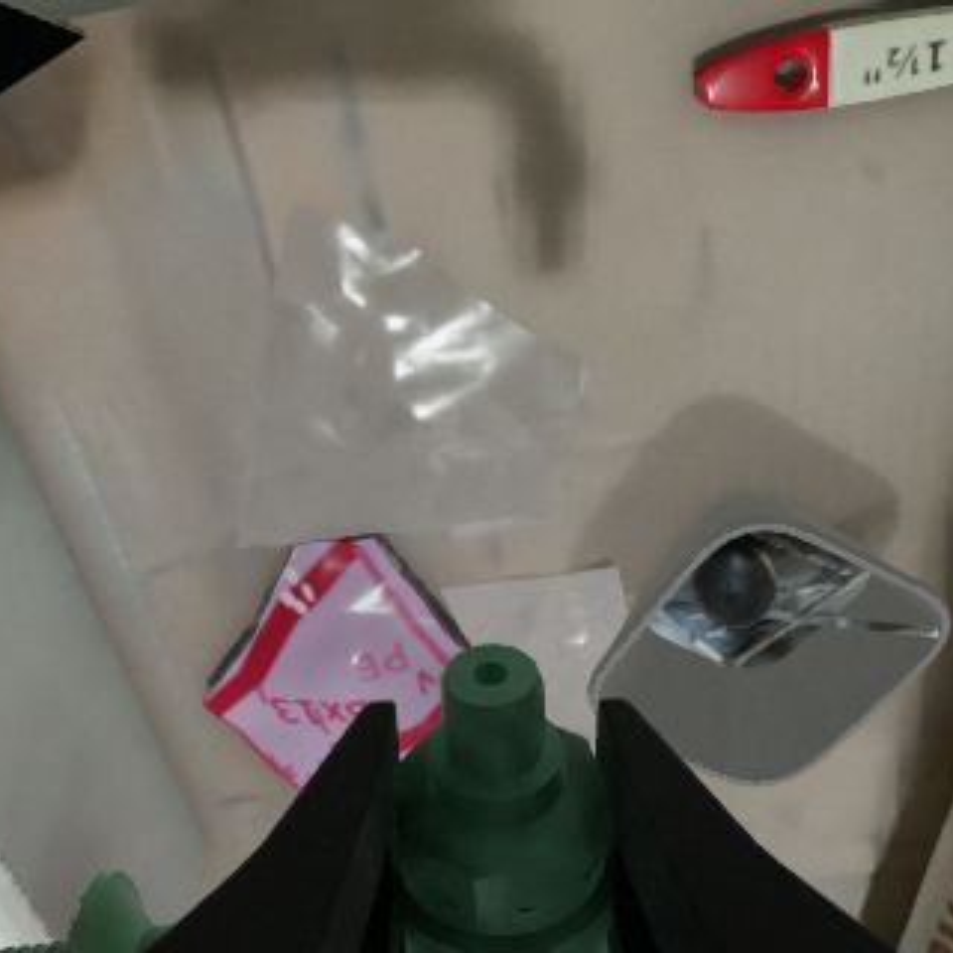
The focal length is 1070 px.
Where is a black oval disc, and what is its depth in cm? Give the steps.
Location: (757, 591)
Opposite edges: (706, 617), (766, 557)
Size in pixels = √((766 − 706)² + (617 − 557)²) = 85 px
Physical size ≈ 2.7 cm
Depth = focal length × physical size / size in pixels = 1070 × 2.7 / 85 = 34.0 cm
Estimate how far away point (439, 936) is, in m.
0.100
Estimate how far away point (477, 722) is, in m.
0.094
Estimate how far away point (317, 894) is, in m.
0.074
